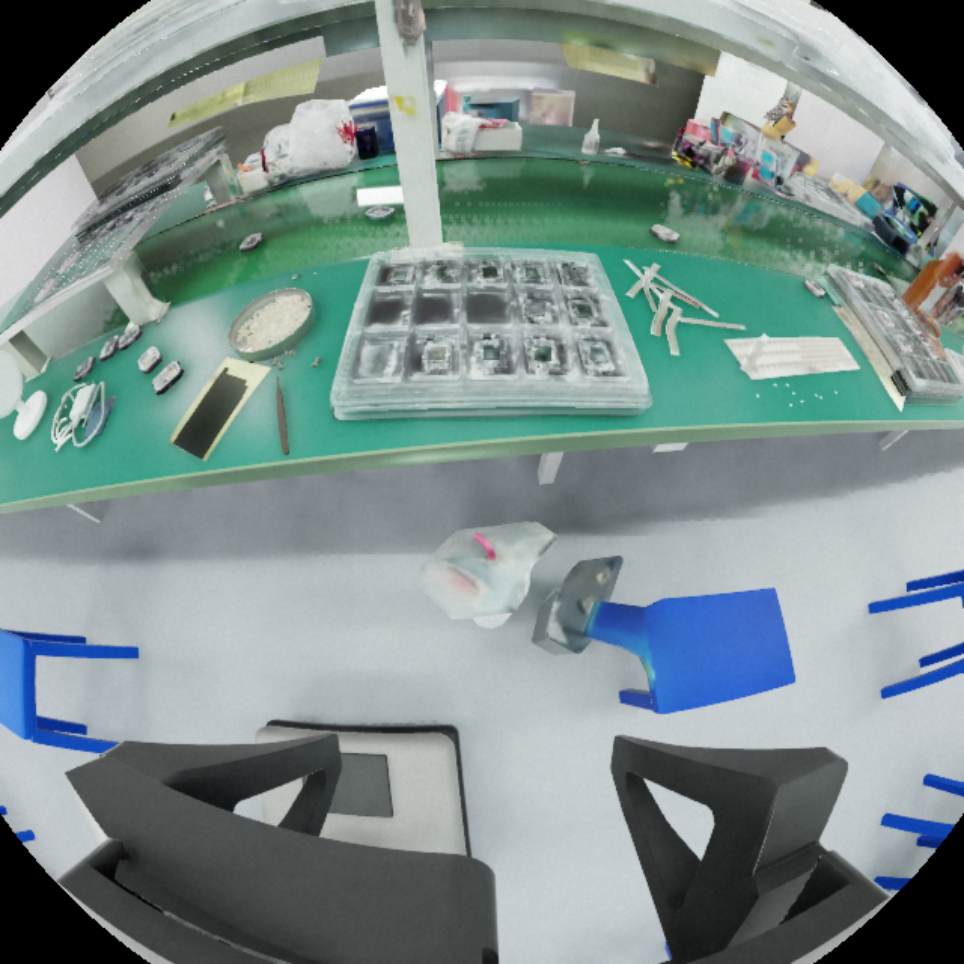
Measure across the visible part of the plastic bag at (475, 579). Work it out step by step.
Physical size ≈ 18.8 cm
Opposite edges: (446, 612), (530, 522)
Apparent size = sqrt((530 - 446)^2 + (612 - 522)^2) = 123 px
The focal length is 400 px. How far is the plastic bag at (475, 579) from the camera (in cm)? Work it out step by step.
Depth = focal length * physical size / apparent size = 400 * 18.8 / 123 = 61.1 cm
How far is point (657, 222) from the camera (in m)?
0.563
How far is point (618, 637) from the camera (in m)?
0.691
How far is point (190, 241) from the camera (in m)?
0.591
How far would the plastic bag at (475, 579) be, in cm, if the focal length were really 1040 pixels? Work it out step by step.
Depth = focal length * physical size / apparent size = 1040 * 18.8 / 123 = 159.0 cm
